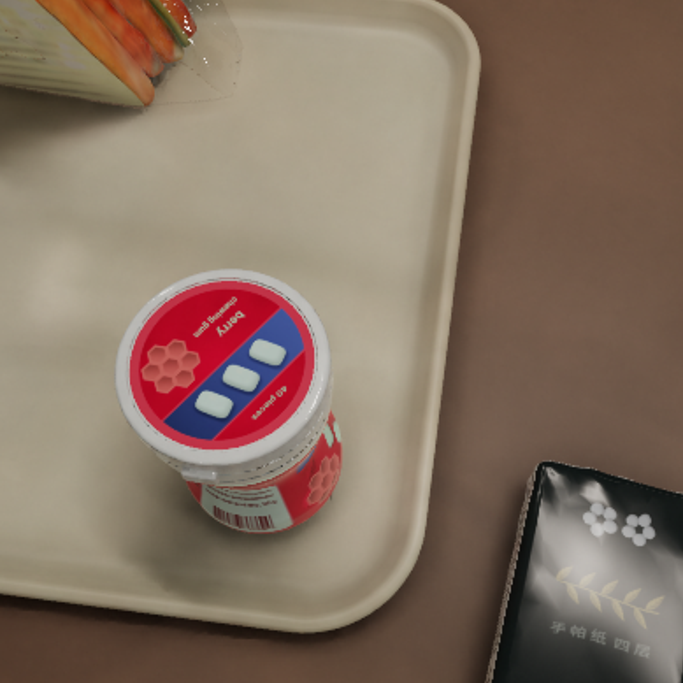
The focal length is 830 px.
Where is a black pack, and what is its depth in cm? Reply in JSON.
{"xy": [625, 583], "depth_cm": 24.5}
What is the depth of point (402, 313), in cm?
30.5
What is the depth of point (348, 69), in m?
0.349
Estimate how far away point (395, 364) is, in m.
0.298
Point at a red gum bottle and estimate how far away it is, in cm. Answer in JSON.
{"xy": [304, 488], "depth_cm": 25.4}
